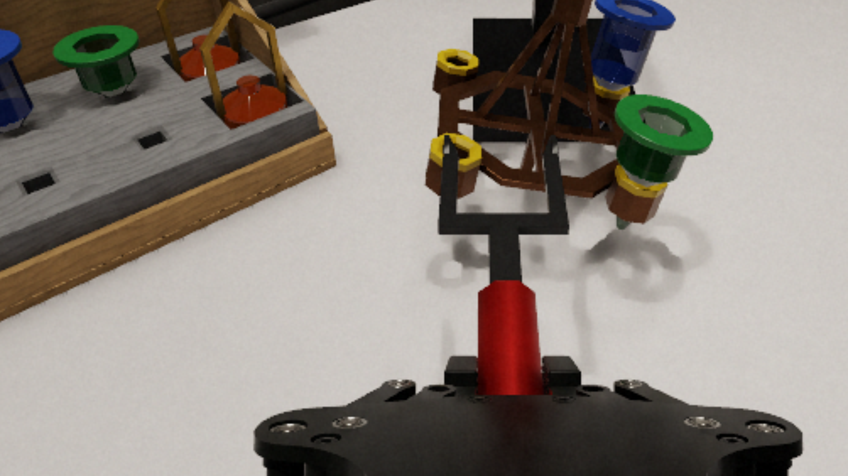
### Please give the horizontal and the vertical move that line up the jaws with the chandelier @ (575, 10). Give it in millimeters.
Move the gripper 35 millimeters to the right and 136 millimeters up.

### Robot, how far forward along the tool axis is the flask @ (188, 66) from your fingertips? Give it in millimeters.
238 millimeters in the pointing direction.

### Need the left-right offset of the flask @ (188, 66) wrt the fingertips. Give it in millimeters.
My estimate is 191 millimeters to the left.

